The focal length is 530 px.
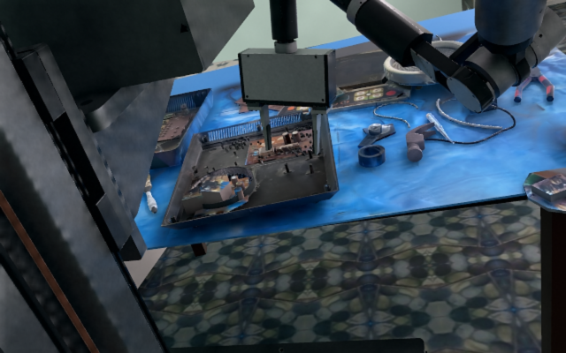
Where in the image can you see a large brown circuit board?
[286, 142]

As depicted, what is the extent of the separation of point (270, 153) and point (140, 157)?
634 mm

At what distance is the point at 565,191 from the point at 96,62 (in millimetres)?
660

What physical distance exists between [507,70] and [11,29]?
1.665 ft

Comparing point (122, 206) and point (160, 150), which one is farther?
point (160, 150)

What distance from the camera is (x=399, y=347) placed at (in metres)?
0.91

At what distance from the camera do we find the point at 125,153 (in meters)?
0.43

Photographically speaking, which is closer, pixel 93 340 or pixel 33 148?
pixel 33 148

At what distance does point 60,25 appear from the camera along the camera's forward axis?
15.27 inches

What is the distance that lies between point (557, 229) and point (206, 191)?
57.9 cm

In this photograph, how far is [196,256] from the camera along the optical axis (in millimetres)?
1927

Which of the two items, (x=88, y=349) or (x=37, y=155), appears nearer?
(x=37, y=155)

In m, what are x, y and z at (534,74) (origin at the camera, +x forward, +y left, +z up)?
(1.104, -0.521, 0.211)

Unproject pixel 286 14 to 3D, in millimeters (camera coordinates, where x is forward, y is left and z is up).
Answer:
(816, -5, 248)

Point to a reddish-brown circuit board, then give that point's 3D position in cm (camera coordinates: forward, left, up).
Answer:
(178, 124), at (136.5, 26.8, 13.2)

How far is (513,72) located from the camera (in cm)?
61.5

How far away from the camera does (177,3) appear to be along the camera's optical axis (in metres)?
0.36

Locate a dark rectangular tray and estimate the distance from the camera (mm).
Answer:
(227, 155), 1134 mm

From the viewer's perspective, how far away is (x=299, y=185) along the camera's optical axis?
3.112ft

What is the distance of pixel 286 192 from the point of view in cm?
93.9
